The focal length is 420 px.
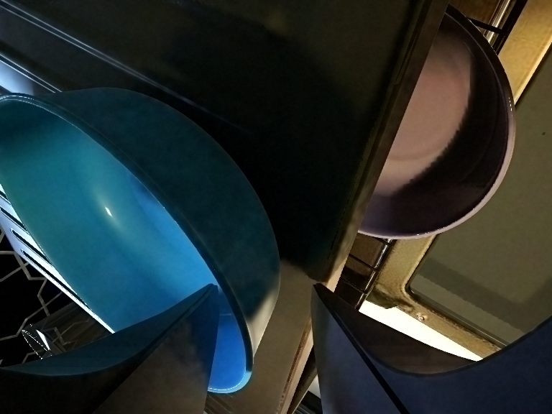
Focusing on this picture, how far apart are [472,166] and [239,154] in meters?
0.119

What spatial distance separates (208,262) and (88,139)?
0.318 feet

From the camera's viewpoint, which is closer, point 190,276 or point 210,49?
point 210,49

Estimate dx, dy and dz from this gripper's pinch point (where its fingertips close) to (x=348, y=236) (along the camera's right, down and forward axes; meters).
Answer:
(0.027, -0.018, 0.001)

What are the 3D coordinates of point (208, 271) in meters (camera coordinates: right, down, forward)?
(-0.029, 0.028, 0.180)

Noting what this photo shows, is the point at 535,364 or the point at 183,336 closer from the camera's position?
the point at 535,364

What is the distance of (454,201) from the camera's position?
0.190 m

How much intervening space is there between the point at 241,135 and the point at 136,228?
0.297 ft

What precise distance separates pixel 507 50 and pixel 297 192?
18.7 centimetres

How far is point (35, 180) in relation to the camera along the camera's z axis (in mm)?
163

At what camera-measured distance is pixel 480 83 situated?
0.178 m

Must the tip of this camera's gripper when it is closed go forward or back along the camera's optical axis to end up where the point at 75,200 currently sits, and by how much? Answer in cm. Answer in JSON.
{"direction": "forward", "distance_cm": 4.6}

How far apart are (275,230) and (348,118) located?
0.174ft

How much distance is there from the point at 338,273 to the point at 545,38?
180 mm

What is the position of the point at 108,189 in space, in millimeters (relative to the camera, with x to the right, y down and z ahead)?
(-73, -8, 182)

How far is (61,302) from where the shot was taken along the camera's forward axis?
0.710m

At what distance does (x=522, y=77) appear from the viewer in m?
0.240

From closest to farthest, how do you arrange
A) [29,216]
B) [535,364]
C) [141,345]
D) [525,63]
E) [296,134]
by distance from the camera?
[535,364]
[141,345]
[296,134]
[29,216]
[525,63]

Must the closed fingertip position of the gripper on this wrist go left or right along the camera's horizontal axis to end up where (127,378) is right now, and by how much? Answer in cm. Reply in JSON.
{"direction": "left", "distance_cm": 1.7}

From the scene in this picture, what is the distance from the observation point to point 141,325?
8.2cm

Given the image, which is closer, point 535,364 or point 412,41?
point 535,364

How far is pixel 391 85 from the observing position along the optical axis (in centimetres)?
9.0

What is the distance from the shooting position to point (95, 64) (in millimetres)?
148

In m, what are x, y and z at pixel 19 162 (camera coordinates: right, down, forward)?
(-0.094, -0.016, 0.153)

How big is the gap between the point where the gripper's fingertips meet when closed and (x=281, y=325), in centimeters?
4.9

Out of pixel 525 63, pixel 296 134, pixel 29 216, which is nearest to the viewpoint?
pixel 296 134

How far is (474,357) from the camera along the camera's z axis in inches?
19.45
